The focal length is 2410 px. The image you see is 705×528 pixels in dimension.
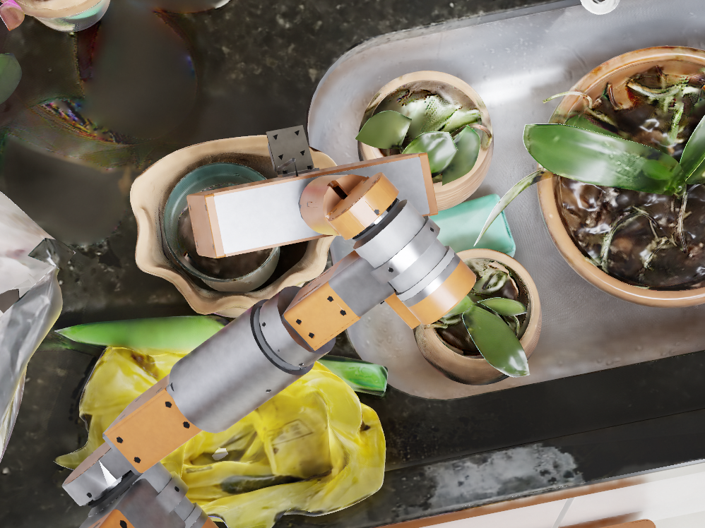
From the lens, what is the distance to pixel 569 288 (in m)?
2.106

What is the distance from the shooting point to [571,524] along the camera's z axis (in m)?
2.662

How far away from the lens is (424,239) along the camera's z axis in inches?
59.12

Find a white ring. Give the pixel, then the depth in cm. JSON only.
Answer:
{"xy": [589, 6], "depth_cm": 201.5}

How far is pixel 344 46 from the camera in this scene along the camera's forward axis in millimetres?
2019

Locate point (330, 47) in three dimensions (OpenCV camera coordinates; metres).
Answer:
(-0.018, -0.181, 2.019)

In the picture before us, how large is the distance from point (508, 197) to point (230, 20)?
277 millimetres

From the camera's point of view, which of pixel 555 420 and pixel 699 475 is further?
pixel 699 475

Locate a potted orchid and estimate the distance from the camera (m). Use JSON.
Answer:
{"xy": [618, 139], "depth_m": 1.971}

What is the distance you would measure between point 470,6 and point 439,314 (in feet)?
1.883

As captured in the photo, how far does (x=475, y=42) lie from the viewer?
208.0 centimetres

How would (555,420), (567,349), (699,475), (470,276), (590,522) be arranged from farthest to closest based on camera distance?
(590,522) → (699,475) → (567,349) → (555,420) → (470,276)

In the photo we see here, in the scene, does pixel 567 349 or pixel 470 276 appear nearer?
pixel 470 276

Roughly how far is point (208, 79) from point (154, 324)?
0.772 feet

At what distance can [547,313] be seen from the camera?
6.889 feet

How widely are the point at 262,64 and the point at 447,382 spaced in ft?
1.045

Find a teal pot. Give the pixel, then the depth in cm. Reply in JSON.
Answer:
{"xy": [256, 278], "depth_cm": 189.4}

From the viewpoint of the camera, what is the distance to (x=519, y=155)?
2.133 metres

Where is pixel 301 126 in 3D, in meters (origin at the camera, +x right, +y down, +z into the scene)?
(-0.037, -0.098, 1.726)

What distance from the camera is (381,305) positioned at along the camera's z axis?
2099mm
